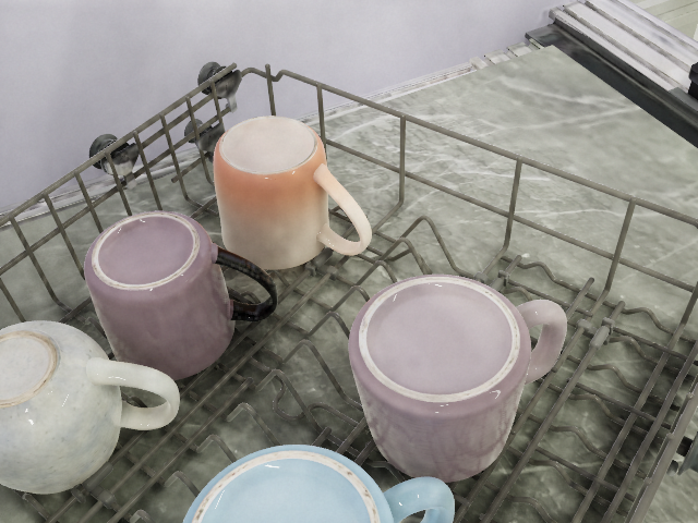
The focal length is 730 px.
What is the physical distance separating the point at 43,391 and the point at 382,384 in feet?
0.619

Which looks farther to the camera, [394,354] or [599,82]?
[599,82]

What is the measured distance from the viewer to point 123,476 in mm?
462

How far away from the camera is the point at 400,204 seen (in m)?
0.625

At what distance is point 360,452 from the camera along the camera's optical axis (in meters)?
0.468

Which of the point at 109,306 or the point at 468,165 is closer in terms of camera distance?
the point at 109,306

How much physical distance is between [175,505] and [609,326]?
319mm

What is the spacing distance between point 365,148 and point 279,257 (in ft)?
0.604

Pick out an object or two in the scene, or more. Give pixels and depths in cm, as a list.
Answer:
- mauve cup [422, 363]: 40.3 cm
- purple cup [184, 328]: 47.4 cm
- peach cup [252, 167]: 52.3 cm
- grey wire dish rack [110, 159]: 56.1 cm
- cream white mug [63, 421]: 40.7 cm

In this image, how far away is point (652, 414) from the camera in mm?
478

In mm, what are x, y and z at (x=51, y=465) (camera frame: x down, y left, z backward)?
(116, 169, -414)

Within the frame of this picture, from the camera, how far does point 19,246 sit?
0.633 metres

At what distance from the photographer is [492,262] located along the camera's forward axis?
57.0 cm

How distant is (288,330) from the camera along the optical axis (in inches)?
21.57

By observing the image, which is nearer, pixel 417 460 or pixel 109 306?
pixel 417 460

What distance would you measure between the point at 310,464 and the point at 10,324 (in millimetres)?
328

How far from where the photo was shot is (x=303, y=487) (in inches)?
13.99

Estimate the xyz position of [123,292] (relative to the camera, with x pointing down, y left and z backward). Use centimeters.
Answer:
(1.9, 13.9, -45.0)
